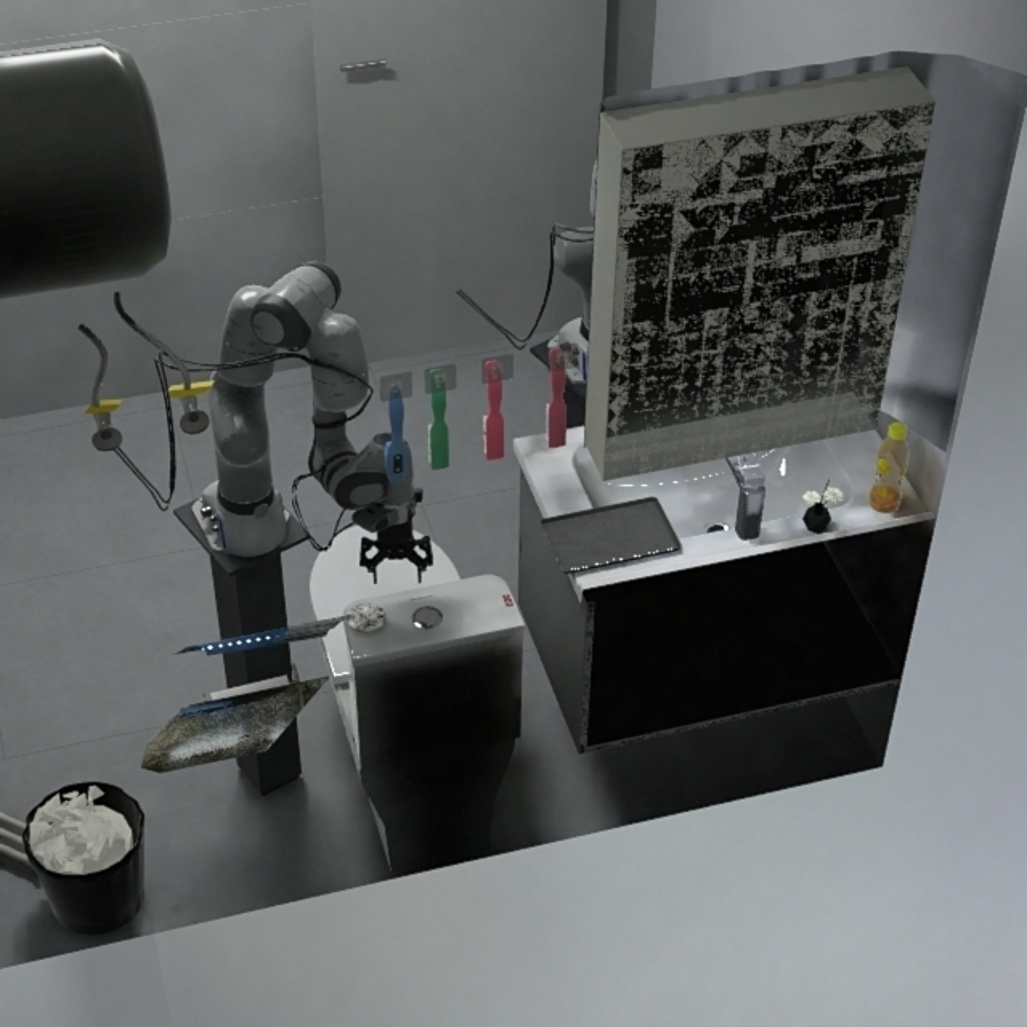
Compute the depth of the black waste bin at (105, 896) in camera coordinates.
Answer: About 4.41 m.
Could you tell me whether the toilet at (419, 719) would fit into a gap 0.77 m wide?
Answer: Yep.
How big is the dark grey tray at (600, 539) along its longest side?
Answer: About 0.27 m.
